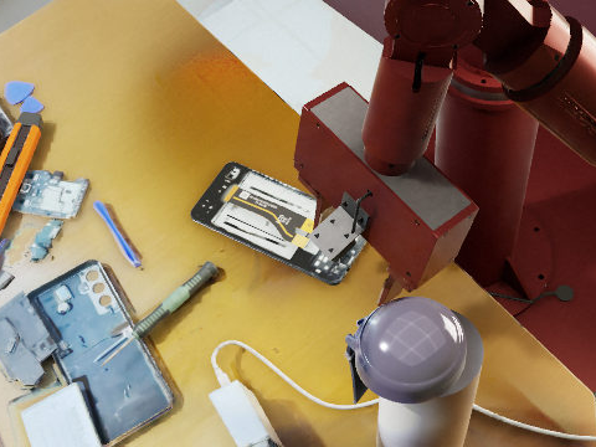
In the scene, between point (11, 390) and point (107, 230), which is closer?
point (11, 390)

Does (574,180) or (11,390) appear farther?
(574,180)

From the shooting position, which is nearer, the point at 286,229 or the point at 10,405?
the point at 10,405

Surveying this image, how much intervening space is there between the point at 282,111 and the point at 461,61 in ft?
0.786

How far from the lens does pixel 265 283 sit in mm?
854

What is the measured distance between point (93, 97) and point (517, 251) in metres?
0.764

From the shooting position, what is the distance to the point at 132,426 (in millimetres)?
792

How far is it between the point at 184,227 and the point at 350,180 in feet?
0.859

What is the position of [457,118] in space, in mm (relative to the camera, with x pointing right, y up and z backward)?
(193, 127, -1126)

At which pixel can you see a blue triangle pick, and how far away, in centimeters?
(11, 93), 100.6 centimeters

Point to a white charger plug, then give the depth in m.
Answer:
(231, 397), 0.747 m

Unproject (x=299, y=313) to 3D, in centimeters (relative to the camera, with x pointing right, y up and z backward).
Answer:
(0.2, -8.0, -83.4)

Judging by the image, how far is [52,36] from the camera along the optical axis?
3.444 feet

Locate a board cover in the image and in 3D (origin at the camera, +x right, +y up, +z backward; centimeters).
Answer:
(40,337), at (-22.7, -10.0, -83.5)

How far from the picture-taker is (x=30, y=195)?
93.0 centimetres

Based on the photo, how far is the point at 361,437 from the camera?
0.768 m

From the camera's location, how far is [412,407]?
1.943ft

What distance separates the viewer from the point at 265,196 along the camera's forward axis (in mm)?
902

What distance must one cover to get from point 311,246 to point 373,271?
2.47 inches

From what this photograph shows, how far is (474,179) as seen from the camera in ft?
3.960

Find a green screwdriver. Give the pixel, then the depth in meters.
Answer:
(171,301), 0.834 meters
